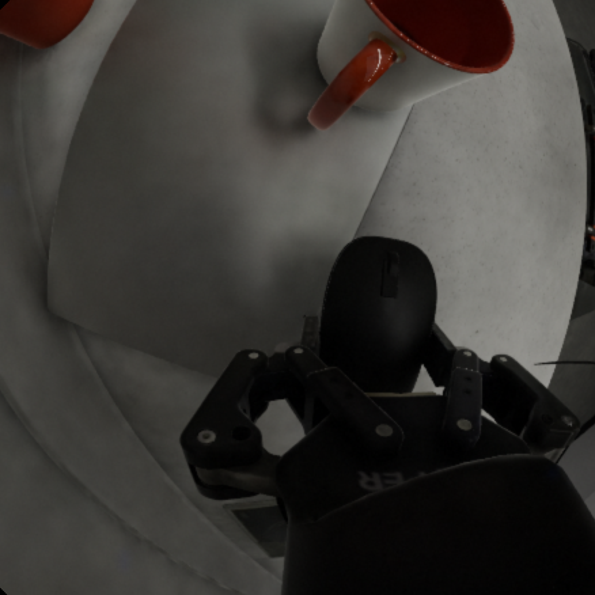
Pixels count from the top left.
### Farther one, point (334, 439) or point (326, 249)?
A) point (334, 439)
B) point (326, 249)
B

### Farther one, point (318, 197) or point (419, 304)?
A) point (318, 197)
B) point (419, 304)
A

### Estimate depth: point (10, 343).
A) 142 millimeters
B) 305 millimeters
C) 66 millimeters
A

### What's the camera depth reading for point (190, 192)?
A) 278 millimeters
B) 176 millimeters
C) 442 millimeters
B

